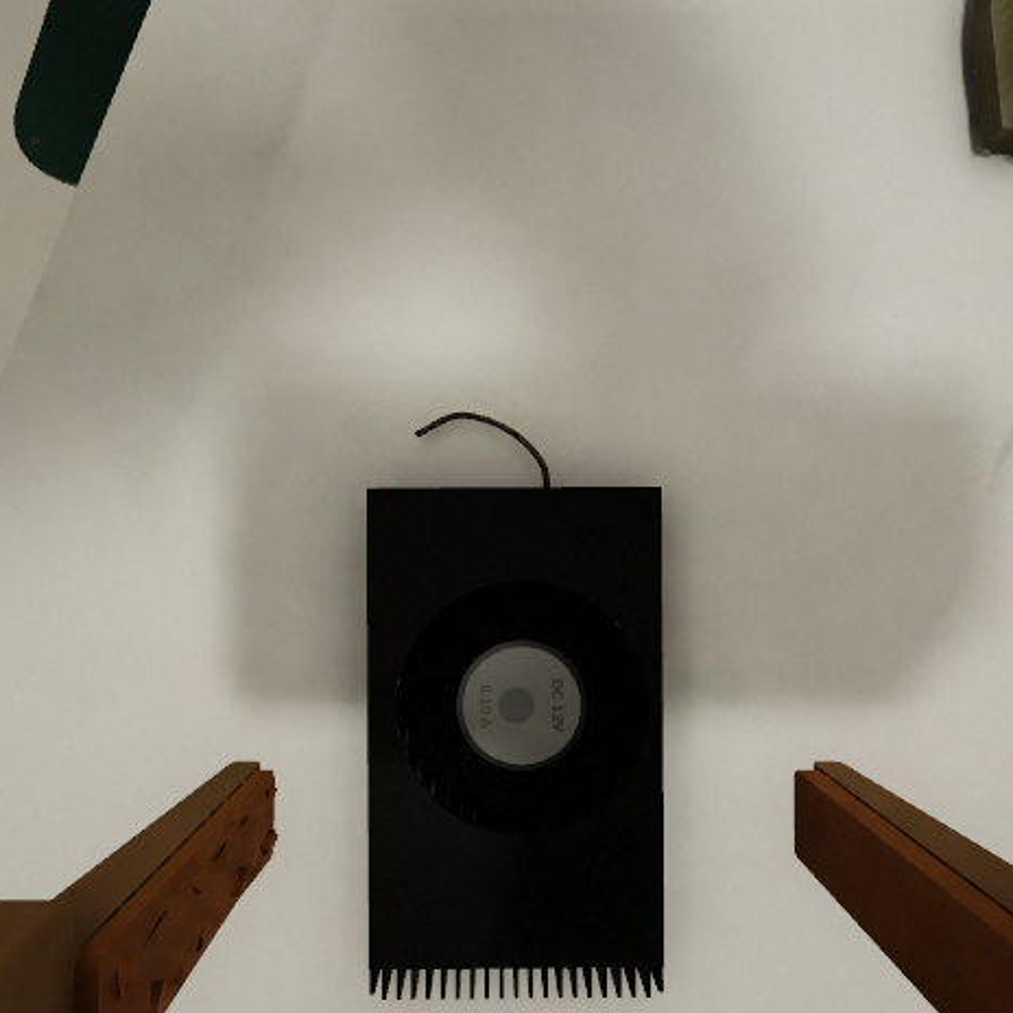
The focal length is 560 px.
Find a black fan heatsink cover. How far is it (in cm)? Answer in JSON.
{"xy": [477, 876], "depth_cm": 10.4}
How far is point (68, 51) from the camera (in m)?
0.68
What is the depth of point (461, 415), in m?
0.12
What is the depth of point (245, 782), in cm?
7.4
